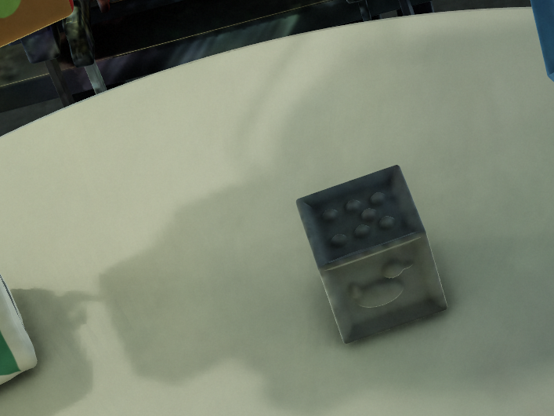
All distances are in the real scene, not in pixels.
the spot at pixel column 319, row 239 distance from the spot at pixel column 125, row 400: 12.9 cm.
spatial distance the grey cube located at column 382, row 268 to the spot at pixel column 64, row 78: 40.8 cm.
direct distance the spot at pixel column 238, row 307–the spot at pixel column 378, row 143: 13.3 cm.
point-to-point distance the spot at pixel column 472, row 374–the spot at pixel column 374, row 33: 28.7 cm.
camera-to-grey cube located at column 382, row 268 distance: 86.5 cm.
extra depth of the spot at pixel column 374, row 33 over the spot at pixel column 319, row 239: 19.9 cm.
